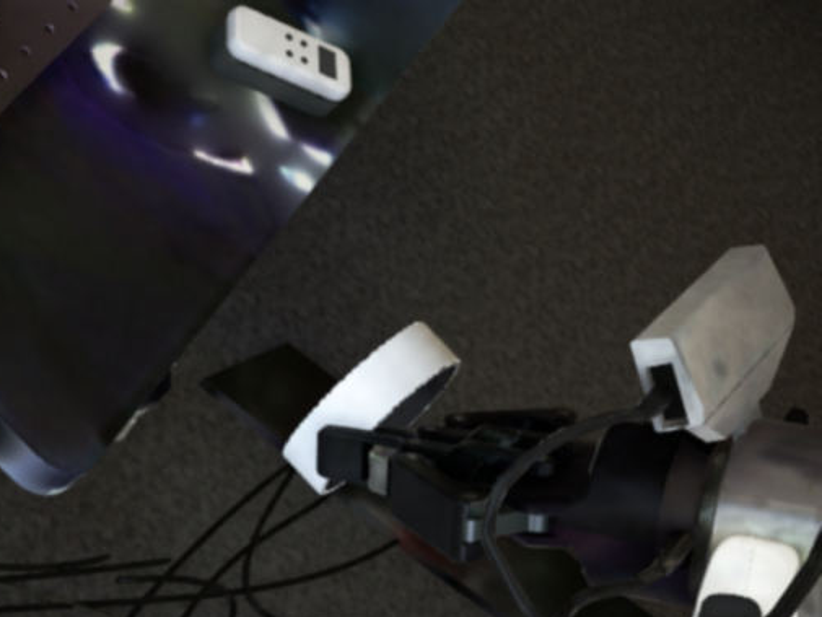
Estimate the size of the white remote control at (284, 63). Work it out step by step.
Physical size ~ 8.4 cm
Edge pixels: (210, 31), (349, 92)
Size in the image = sqrt((349 - 210)**2 + (92 - 31)**2) = 152 px
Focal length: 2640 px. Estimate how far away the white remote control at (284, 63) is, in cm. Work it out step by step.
Depth = focal length * physical size / size in the image = 2640 * 8.4 / 152 = 145.9 cm
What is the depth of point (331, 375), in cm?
248.4
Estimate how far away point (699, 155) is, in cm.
305.4
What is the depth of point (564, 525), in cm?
105.6
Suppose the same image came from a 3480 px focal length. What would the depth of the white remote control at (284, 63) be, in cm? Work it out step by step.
Depth = focal length * physical size / size in the image = 3480 * 8.4 / 152 = 192.3 cm
